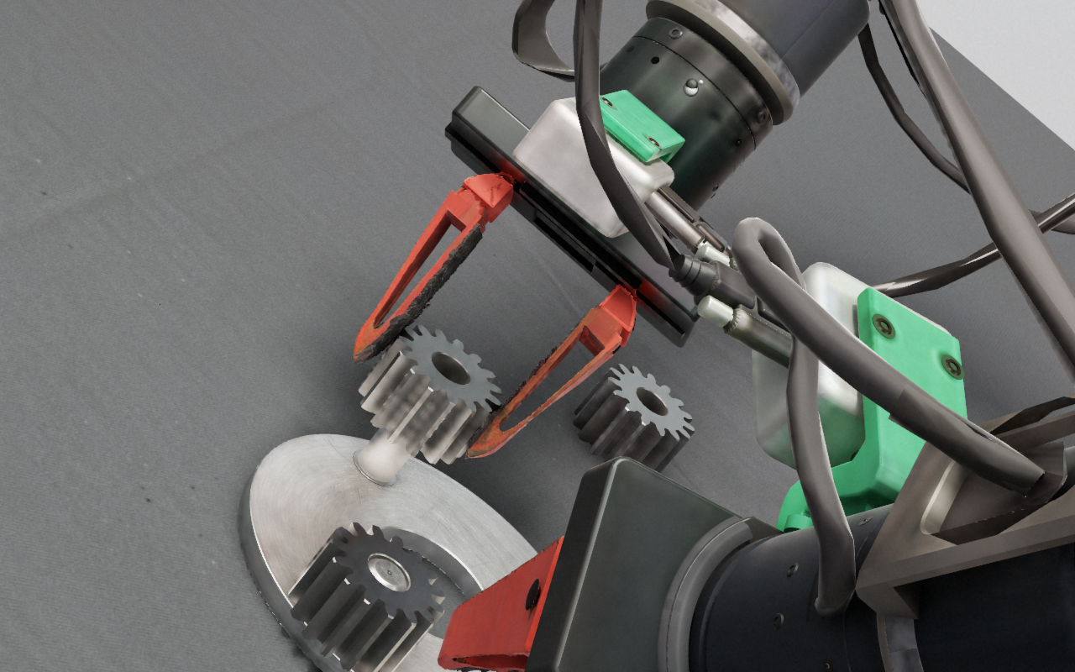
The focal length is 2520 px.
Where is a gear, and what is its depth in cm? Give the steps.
Position in the image: (369, 618)
Edges: (313, 557), (418, 643)
Size in pixels = √((418 - 313)² + (643 - 557)²) = 136 px
Real size ≈ 4.2 cm
Distance from the camera = focal length × real size / size in pixels = 2520 × 4.2 / 136 = 77.8 cm
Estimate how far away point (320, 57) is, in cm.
111.6
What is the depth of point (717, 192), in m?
1.286
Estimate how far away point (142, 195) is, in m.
0.930
